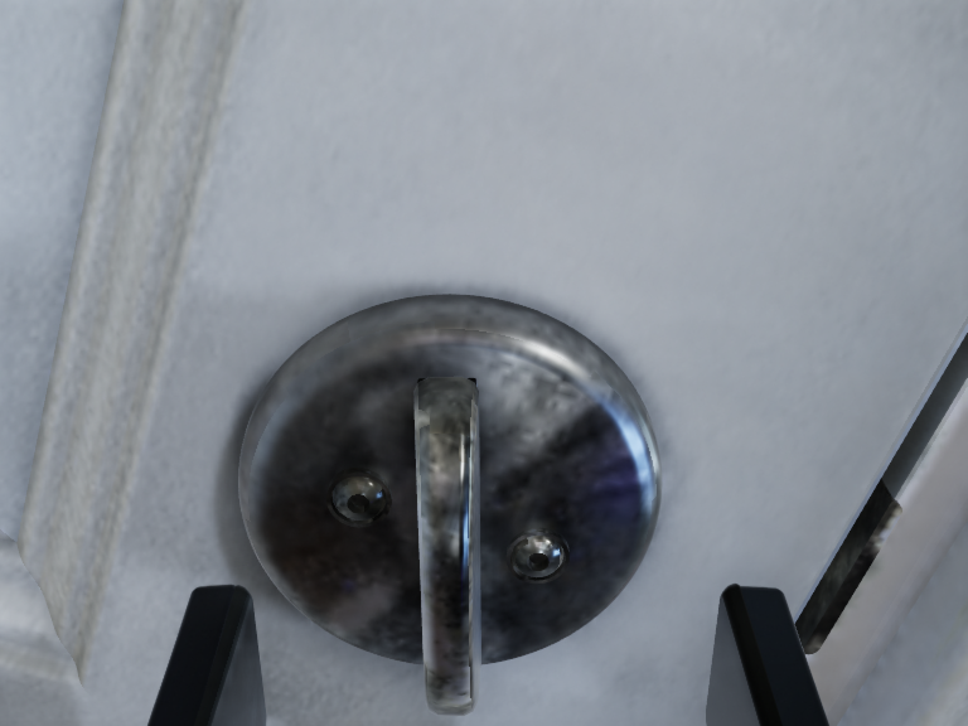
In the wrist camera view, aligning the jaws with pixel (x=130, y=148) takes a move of 4.9 cm to the left and 4.8 cm up.
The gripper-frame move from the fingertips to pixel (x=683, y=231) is 2.7 cm to the right, 3.9 cm up and 3.4 cm forward.
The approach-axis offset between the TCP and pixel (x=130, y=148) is 4.1 cm.
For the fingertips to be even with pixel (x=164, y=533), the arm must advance 3.2 cm.
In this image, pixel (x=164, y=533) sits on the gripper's left.
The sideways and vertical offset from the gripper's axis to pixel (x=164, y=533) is 4.9 cm to the left and 1.1 cm down.
